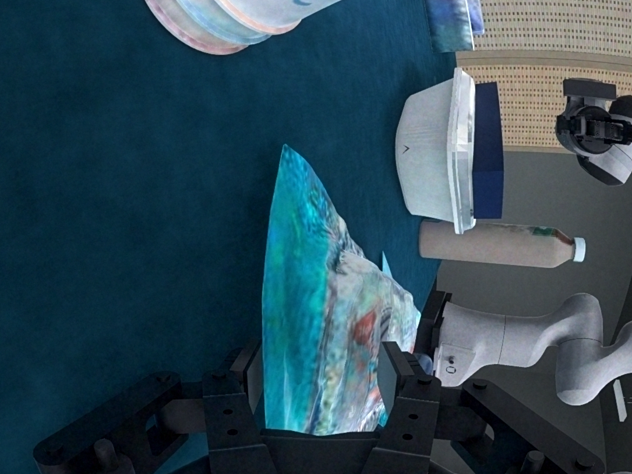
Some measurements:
**The white plastic food tub at (x=427, y=112) from the drink bottle at (x=431, y=237), distance? Reply in plain English.**
From the white plastic food tub at (x=427, y=112) to the drink bottle at (x=431, y=237) it is 173 millimetres.

**Camera-to-dark blue box at (x=490, y=131) range? Reply in plain English.**
The dark blue box at (x=490, y=131) has a depth from the camera of 287 millimetres.

**Tell me how far it is between point (x=511, y=138) and the dark blue box at (x=490, y=131). Reply in plain English.**
The distance from point (x=511, y=138) to the dark blue box at (x=490, y=131) is 1272 millimetres.

**At what distance from the camera does the white plastic food tub at (x=427, y=112) appear? Reply in plain English.**
From the look of it, the white plastic food tub at (x=427, y=112) is 317 millimetres from the camera.

